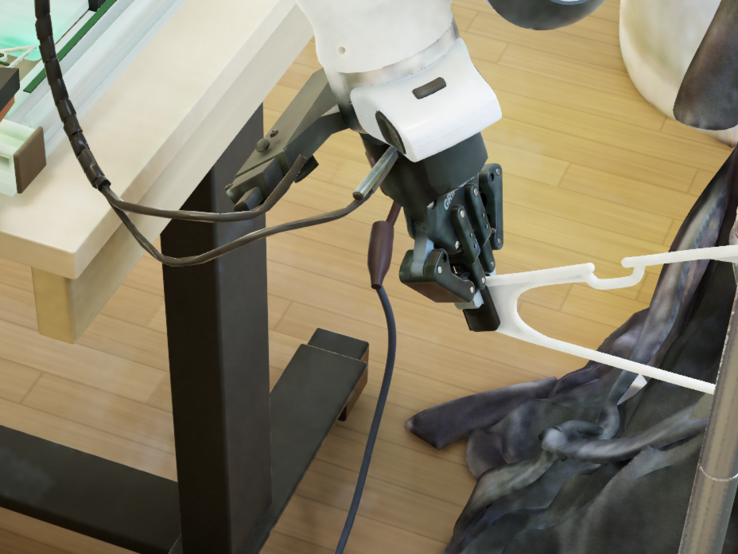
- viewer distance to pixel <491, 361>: 7 ft
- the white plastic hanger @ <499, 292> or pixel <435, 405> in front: the white plastic hanger @ <499, 292>
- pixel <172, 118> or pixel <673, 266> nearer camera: pixel <172, 118>
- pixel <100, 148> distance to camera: 5 ft
